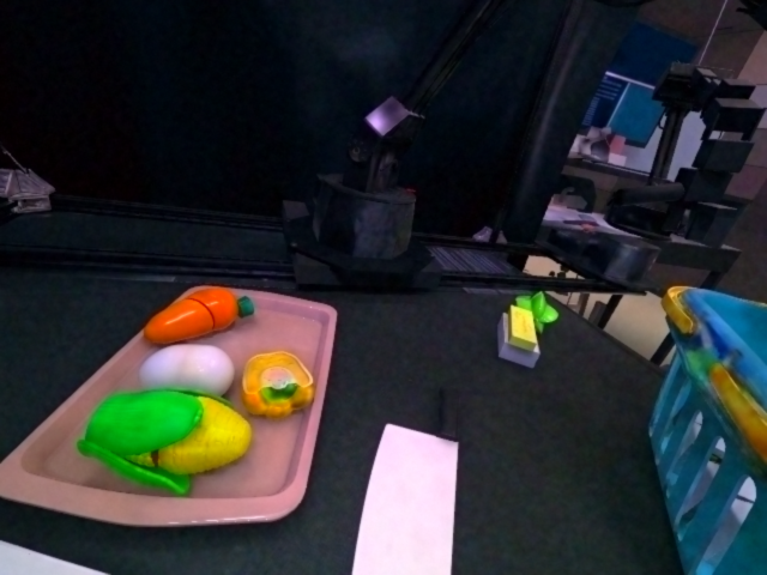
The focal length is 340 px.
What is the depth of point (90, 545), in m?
0.15
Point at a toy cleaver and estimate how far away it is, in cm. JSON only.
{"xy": [397, 530], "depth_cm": 18.3}
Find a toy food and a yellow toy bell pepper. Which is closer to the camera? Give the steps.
Toy food: pixel (171, 327), depth: about 26.4 cm
Yellow toy bell pepper: pixel (265, 376), depth: about 23.7 cm
Compare the depths: 23.7 < 26.4
Closer: yellow toy bell pepper
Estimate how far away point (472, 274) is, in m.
0.51
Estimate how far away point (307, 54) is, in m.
0.53
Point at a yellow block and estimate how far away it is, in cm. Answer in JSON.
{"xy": [526, 340], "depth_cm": 33.9}
